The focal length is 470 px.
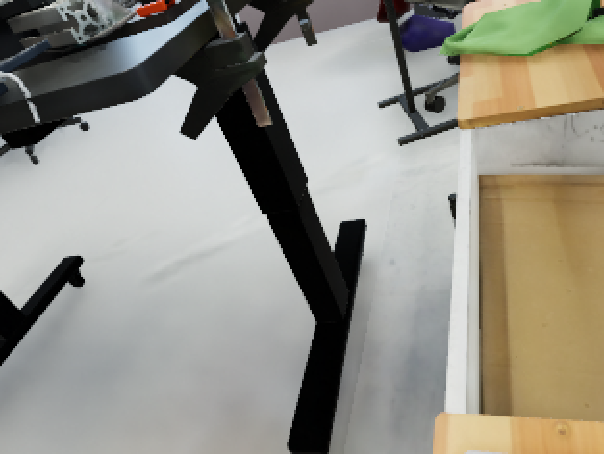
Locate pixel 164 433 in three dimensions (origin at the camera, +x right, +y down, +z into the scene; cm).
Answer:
(-28.6, 43.4, 102.6)

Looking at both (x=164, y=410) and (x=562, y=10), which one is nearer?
(x=562, y=10)

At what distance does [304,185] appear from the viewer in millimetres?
828

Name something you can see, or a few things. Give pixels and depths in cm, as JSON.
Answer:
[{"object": "green cloth", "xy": [585, 14], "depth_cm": 51.3}]

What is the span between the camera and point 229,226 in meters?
1.58

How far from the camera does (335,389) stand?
2.797ft

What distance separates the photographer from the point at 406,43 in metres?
2.21

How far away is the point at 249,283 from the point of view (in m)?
1.31

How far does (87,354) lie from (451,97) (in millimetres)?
1487

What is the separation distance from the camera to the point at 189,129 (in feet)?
1.93

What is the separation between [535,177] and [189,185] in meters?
1.58

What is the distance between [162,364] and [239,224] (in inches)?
20.99

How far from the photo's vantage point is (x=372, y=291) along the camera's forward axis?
3.725ft

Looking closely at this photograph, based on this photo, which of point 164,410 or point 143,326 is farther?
point 143,326

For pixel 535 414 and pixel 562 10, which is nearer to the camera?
pixel 535 414

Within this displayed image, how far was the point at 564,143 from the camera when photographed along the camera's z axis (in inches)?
18.46

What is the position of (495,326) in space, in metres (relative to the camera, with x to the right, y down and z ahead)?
(0.157, 0.079, 0.378)

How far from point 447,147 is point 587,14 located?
1010 millimetres
